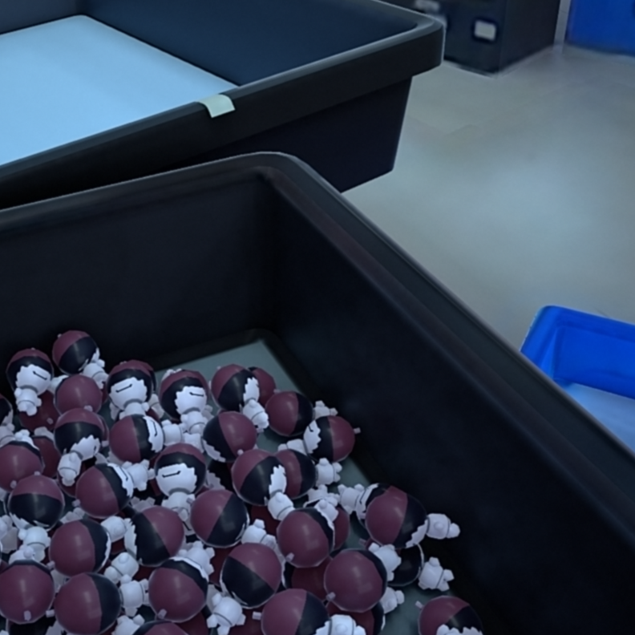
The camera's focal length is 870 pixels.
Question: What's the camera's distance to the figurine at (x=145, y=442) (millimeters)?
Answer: approximately 303 mm

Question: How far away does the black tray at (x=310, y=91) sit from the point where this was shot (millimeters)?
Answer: approximately 442 mm

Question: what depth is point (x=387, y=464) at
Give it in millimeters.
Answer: approximately 328 mm

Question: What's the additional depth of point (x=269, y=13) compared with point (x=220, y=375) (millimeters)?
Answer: approximately 264 mm

